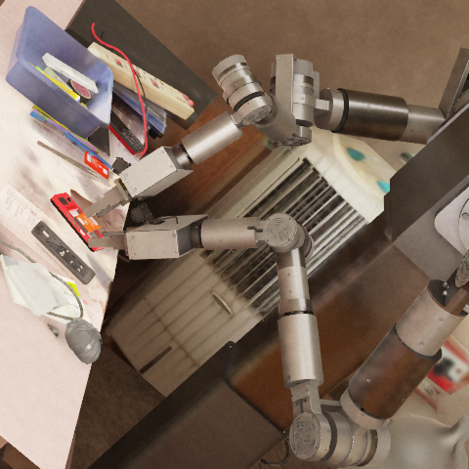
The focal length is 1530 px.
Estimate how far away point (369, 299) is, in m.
2.52
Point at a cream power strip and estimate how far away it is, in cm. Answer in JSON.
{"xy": [166, 100], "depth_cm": 303.6}
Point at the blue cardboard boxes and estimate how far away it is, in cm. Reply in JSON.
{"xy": [133, 115], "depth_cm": 295.7}
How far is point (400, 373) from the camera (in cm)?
219.2
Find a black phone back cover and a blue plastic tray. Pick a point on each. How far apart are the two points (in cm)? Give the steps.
Black phone back cover: at (38, 233), depth ≈ 236.4 cm
Blue plastic tray: at (77, 120), depth ≈ 269.9 cm
Difference across the image ≈ 20.3 cm
Depth difference = 269.9 - 236.4 = 33.5 cm
Distance = √(difference across the image² + depth difference²) = √(20.3² + 33.5²) = 39.2 cm
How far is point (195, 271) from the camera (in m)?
3.82
